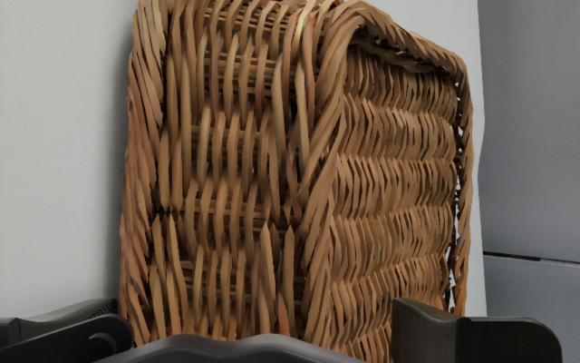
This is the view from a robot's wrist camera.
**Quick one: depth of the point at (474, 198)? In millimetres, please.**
492 millimetres

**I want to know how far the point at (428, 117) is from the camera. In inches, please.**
10.0 inches

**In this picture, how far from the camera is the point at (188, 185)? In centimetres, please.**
18.4 centimetres

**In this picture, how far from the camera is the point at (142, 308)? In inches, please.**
7.2 inches

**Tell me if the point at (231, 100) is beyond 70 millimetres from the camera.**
yes

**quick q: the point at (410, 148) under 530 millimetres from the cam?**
yes

